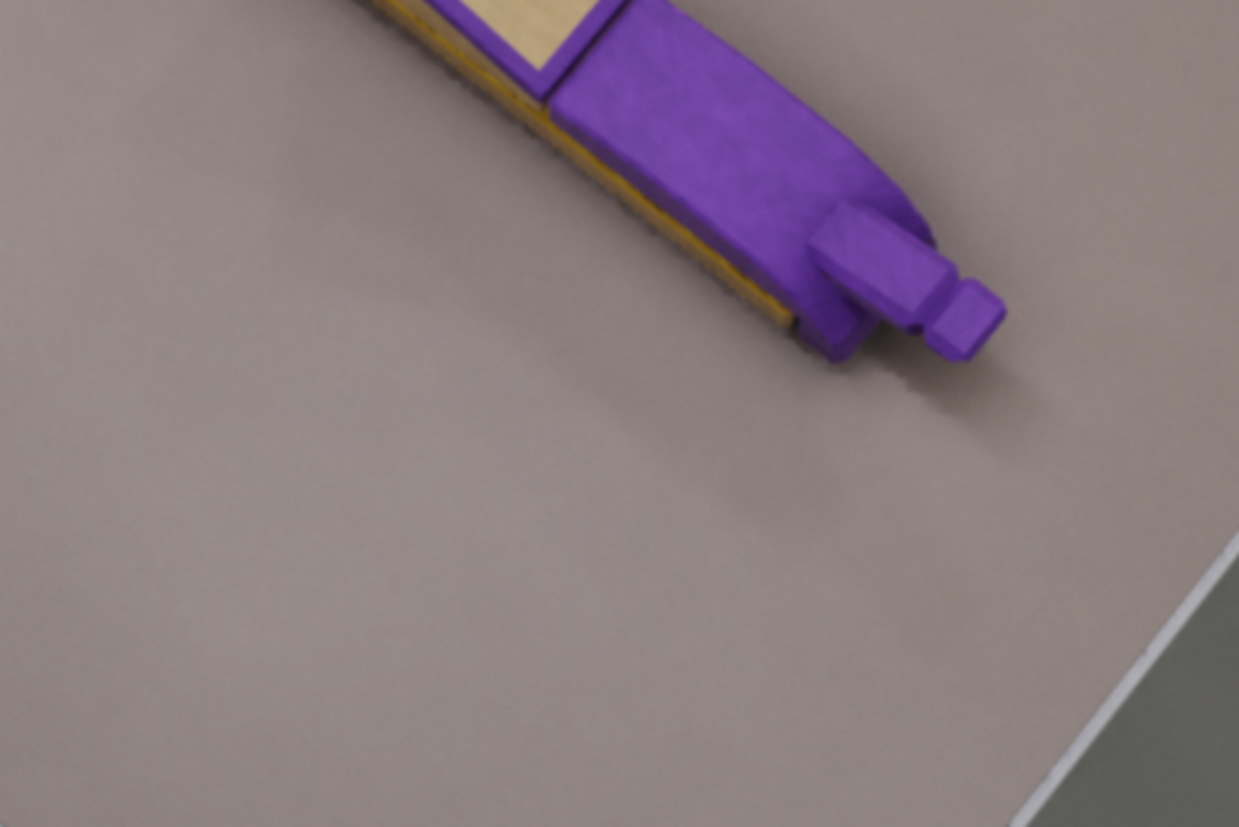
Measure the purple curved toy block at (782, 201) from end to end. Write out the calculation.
Real span ≈ 9.7 cm
Edges: (598, 41), (965, 361)
Apparent span = √((965 - 598)² + (361 - 41)²) = 487 px
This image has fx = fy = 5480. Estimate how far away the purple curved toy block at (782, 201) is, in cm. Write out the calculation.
Depth = focal length · real span / apparent span = 5480 · 9.7 / 487 = 109.1 cm
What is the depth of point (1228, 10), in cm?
111.9
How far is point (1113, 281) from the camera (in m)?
1.11
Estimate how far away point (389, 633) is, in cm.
109.8
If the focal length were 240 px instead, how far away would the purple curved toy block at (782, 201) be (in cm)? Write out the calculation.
Depth = focal length · real span / apparent span = 240 · 9.7 / 487 = 4.8 cm
